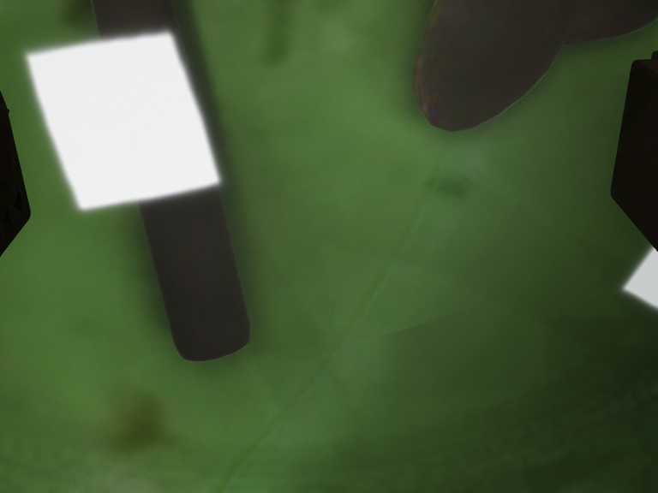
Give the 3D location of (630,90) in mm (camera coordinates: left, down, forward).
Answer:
(-39, -20, 94)

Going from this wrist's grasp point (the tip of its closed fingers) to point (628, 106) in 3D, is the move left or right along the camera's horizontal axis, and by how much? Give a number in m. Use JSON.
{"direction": "right", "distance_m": 0.040}

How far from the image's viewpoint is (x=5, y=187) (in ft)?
0.310

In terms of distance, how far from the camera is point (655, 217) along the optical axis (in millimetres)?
88

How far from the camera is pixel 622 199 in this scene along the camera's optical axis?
0.320ft

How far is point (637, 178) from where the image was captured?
0.304 ft

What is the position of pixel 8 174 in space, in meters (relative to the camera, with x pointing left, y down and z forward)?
(0.041, -0.009, 0.093)

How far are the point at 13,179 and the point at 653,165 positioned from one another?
8.1 centimetres

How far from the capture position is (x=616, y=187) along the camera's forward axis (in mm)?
100

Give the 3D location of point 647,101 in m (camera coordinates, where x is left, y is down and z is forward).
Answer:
(-0.039, -0.018, 0.089)

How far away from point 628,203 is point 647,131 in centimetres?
1.1

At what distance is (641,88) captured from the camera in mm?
91

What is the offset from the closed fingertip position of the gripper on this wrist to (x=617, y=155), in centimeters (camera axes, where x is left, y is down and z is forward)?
(-4.0, 0.2, 0.1)

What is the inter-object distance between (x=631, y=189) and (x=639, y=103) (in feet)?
0.036

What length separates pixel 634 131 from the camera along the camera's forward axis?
0.305 feet

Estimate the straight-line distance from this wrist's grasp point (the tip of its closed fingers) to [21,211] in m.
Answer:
0.042

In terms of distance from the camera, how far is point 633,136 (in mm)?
93

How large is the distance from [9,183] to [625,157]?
0.081m

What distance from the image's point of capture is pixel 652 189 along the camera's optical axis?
0.290 feet
